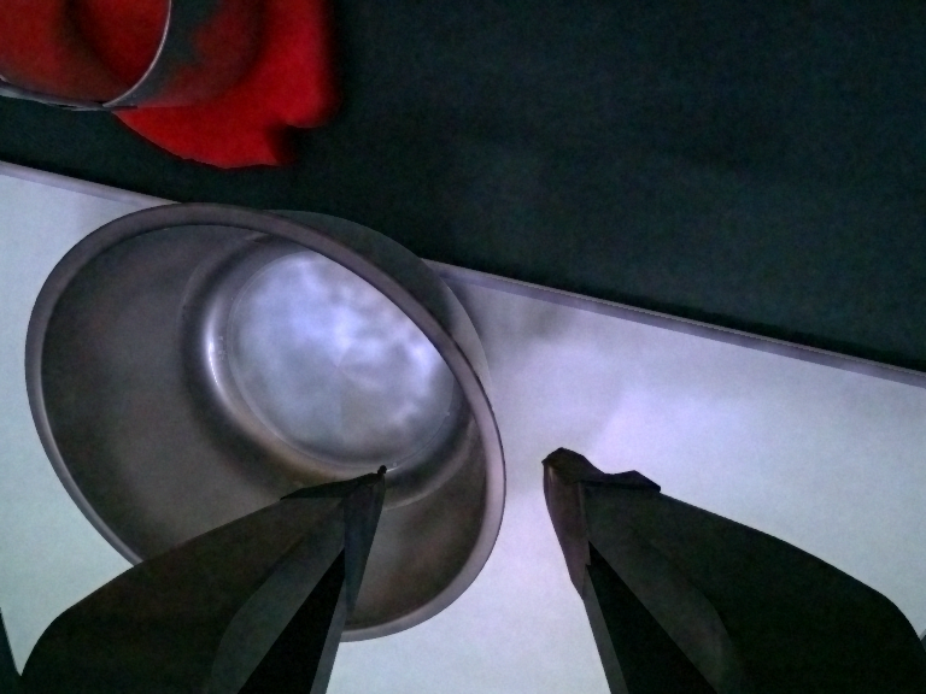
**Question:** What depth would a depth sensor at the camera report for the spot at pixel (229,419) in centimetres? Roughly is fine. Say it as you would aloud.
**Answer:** Nineteen centimetres

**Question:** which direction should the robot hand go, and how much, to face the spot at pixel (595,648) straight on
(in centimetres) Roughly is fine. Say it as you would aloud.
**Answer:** Five centimetres right, then eleven centimetres down

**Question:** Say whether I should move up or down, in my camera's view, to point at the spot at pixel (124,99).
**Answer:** Up

